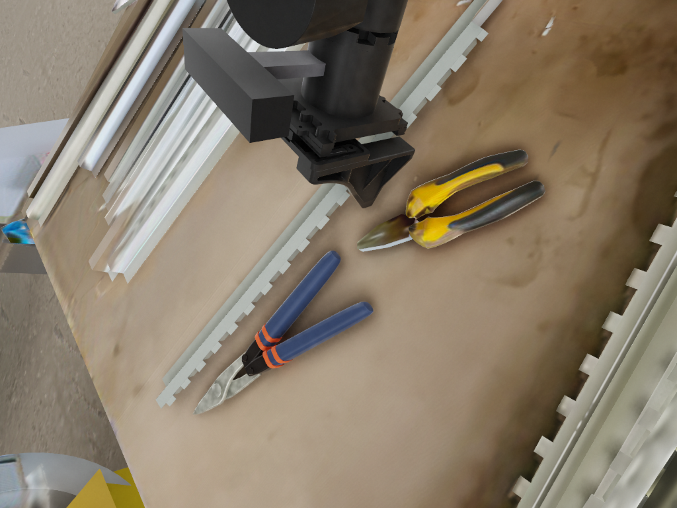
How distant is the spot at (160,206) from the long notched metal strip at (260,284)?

23.1 cm.

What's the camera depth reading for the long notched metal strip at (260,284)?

40.5 cm.

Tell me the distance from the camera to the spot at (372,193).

35.5 cm.

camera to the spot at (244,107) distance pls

20.2 cm.

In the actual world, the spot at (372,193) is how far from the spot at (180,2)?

48.3 cm.

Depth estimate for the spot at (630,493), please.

22.1 cm.

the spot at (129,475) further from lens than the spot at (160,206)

Yes.

